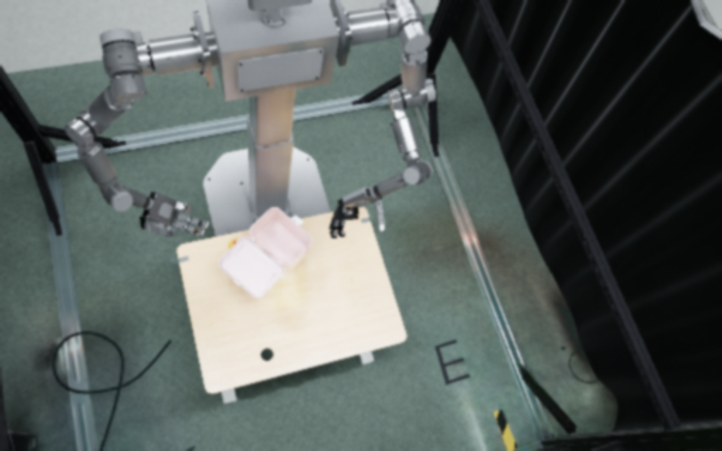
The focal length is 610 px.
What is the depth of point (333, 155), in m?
3.300
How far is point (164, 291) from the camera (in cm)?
290.0
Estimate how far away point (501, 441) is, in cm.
288.5
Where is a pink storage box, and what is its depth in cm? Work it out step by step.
Position in the image: (284, 233)
Endpoints: (236, 283), (300, 219)
Span in pixels = √((300 - 236)² + (283 - 219)²) = 91 px
Physical span ≈ 34.7 cm
Depth = focal length · physical span / span in pixels = 610 · 34.7 / 91 = 232.6 cm
